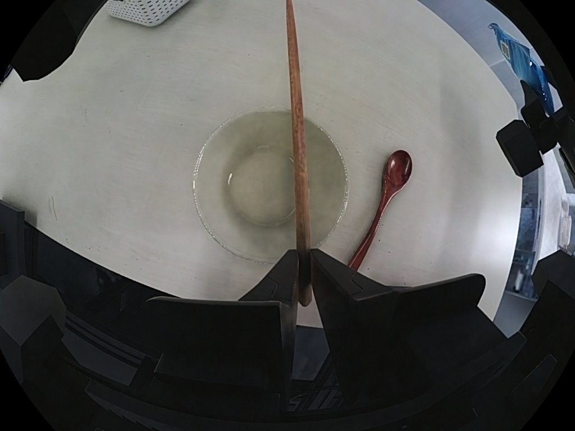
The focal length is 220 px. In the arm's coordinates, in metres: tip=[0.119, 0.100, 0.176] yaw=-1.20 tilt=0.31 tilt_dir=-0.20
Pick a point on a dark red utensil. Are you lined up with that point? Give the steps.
Dark red utensil: pixel (394, 173)
Spot straight below the gripper: (274, 233)
Error right in the picture ≈ 0.154 m
Error up in the picture ≈ 0.063 m
Picture right, in the arm's axes = (cos(yaw), sin(yaw)) = (cos(-1.20), sin(-1.20)) = (0.362, -0.932)
Picture up, in the arm's axes = (-sin(yaw), cos(yaw)) = (0.932, 0.362)
Move = error right · picture right + error up · picture up = 0.154 · (0.362, -0.932) + 0.063 · (0.932, 0.362) = (0.114, -0.121) m
Goal = tip + move = (0.119, 0.100) + (0.114, -0.121) = (0.233, -0.021) m
Distance to move = √(0.114² + (-0.121)²) = 0.166 m
Lined up (within 0.02 m)? 0.166 ≥ 0.02, so no
